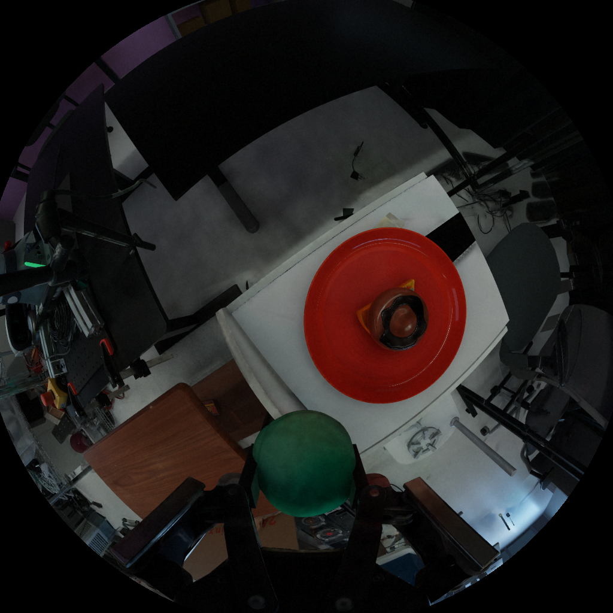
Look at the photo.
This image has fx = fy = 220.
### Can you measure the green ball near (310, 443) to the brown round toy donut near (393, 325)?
128 mm

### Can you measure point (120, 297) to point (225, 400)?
840 mm

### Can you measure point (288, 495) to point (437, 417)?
801 mm

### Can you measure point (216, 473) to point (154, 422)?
156 mm

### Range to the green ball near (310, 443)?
93 mm.

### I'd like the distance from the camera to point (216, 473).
326 mm.

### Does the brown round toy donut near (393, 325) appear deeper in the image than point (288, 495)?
Yep

